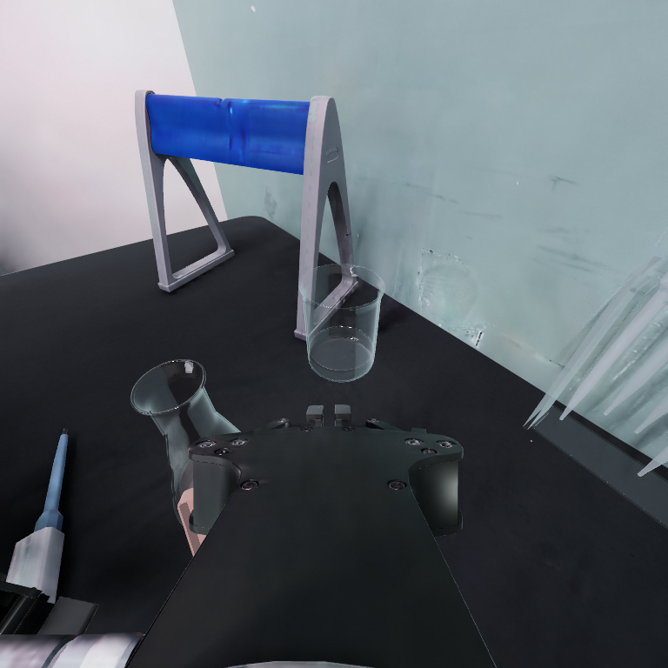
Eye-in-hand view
Out of the translucent tube near x=656, y=360 and the point at x=7, y=122, the one further from the camera is the point at x=7, y=122.
The actual distance between the translucent tube near x=656, y=360 and the clear glass beaker near x=334, y=351 is close to 266 mm.
Between the clear glass beaker near x=334, y=351 and the point at x=257, y=307, the more distant from the lens is the point at x=257, y=307.
The point at x=170, y=191 is at a depth of 964 mm.
Between the point at x=536, y=584 and the point at x=405, y=377, the one closer to the camera is the point at x=536, y=584.
Of the point at x=579, y=412 and the point at x=557, y=594, the more distant from the viewpoint is the point at x=579, y=412.
